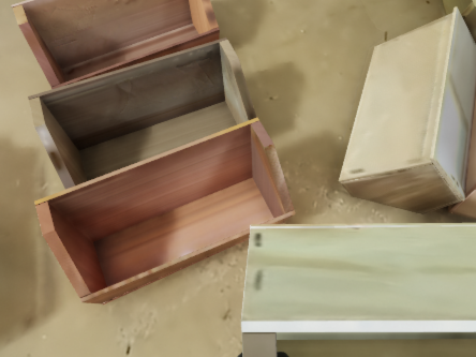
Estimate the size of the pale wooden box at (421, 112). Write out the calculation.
Real size ≈ 13.2 cm
Endpoints: (397, 207), (446, 15)
Size in pixels = √((446 - 397)² + (207 - 15)²) = 198 px
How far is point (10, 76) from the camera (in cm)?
32.0
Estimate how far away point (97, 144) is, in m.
0.289
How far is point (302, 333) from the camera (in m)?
0.136
